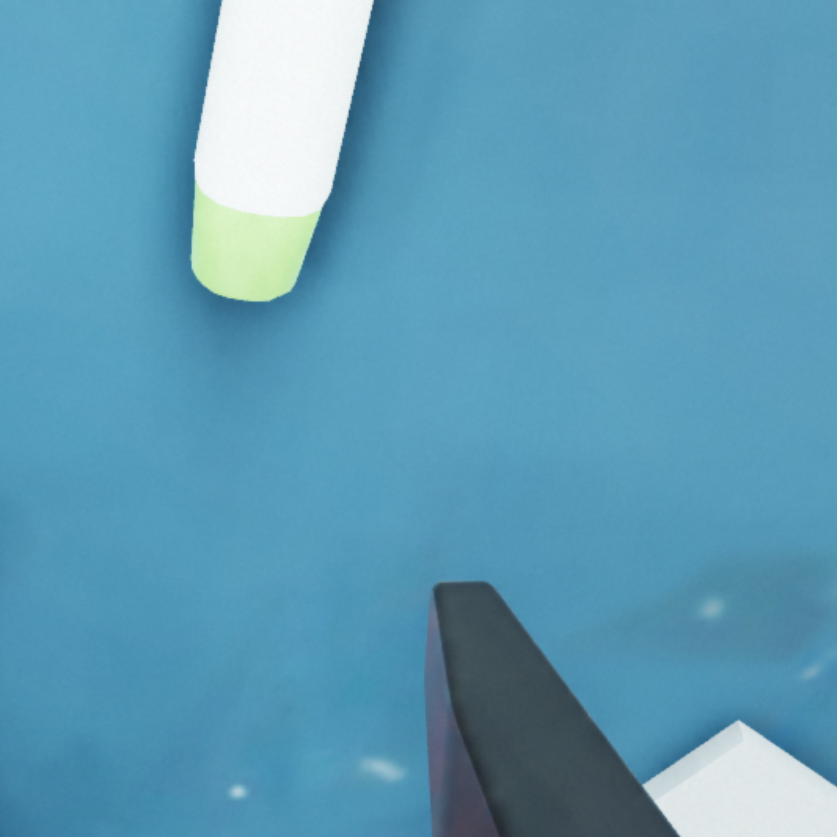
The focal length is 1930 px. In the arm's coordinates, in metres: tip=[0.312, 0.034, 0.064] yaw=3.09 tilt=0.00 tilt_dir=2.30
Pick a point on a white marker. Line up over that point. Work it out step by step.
White marker: pixel (281, 148)
Spot straight below the gripper: (175, 260)
Offset right in the picture ≈ 0.010 m
Offset up in the picture ≈ 0.019 m
Picture right, in the arm's axes = (cos(yaw), sin(yaw)) = (cos(3.09), sin(3.09)) = (-0.999, 0.052)
Picture up, in the arm's axes = (-sin(yaw), cos(yaw)) = (-0.052, -0.999)
Move = offset right × picture right + offset up × picture up = 0.010 × (-0.999, 0.052) + 0.019 × (-0.052, -0.999) = (-0.011, -0.018) m
Target = tip + move = (0.312, 0.034) + (-0.011, -0.018) = (0.301, 0.016) m
Distance to move = √((-0.011)² + (-0.018)²) = 0.021 m
Already lined up (within 0.02 m)? 0.021 ≥ 0.02, so no
